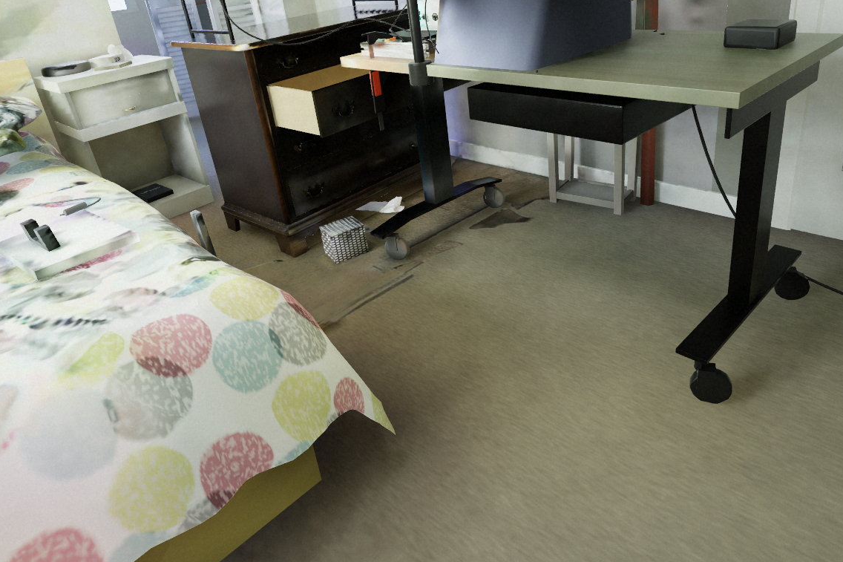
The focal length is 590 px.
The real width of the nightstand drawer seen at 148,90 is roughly 0.15 meters.
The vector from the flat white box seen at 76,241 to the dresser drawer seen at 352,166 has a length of 1.14 meters.
